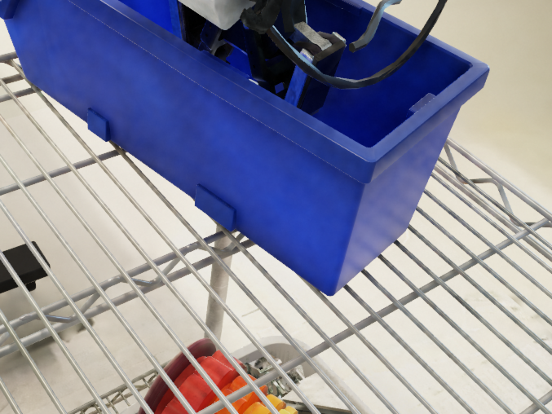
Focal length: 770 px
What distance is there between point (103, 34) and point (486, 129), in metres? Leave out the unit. 1.575
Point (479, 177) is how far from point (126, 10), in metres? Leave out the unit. 1.441
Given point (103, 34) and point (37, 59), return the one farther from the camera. point (37, 59)
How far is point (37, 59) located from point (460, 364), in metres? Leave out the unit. 0.385
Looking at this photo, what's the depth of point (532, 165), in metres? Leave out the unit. 1.863
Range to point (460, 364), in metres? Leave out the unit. 0.480
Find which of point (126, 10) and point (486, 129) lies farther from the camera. point (486, 129)
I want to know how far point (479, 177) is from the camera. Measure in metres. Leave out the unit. 1.803
